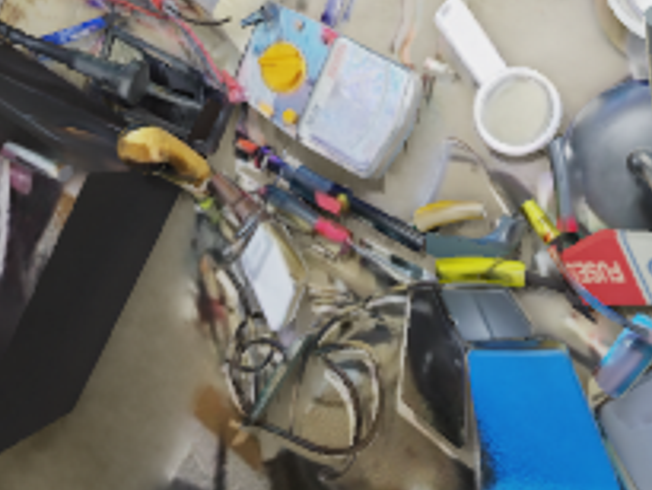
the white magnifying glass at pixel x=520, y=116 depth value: 45.5cm
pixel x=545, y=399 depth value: 47.6cm
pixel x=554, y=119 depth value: 44.3cm
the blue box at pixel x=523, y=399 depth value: 48.3cm
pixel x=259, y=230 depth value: 53.6cm
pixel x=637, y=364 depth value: 43.2cm
